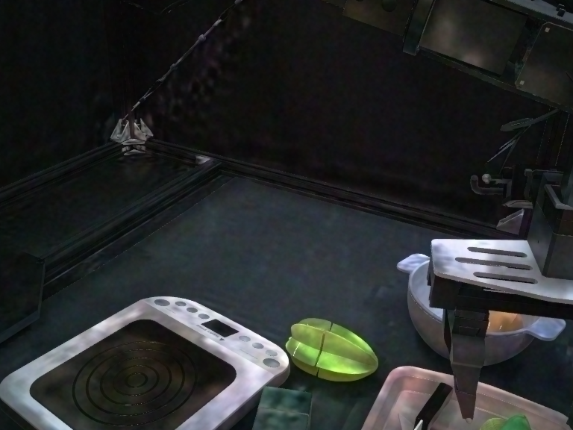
- depth of the green ribbed toy at <303, 356>: 19.8 inches
- depth of the black handled utensil at <425, 420>: 17.6 inches
- depth of the spot at <241, 369>: 18.6 inches
- depth of the spot at <277, 291>: 24.7 inches
- depth of the spot at <170, 378>: 18.2 inches
- depth of the spot at <113, 89>: 36.1 inches
- the spot at <348, 89> observed depth: 30.0 inches
- the spot at <19, 56> depth: 29.3 inches
